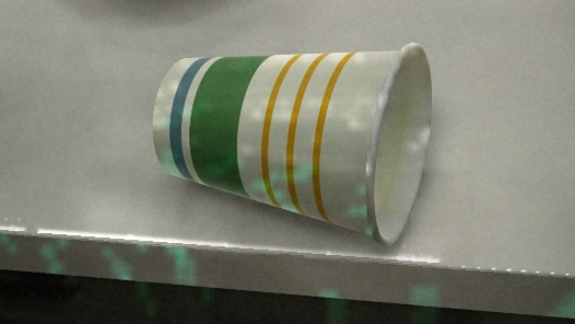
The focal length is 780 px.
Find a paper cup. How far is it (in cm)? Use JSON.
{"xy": [371, 143], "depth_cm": 30.3}
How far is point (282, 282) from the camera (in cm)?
39.2
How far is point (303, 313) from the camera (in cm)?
43.7
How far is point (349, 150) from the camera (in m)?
0.311
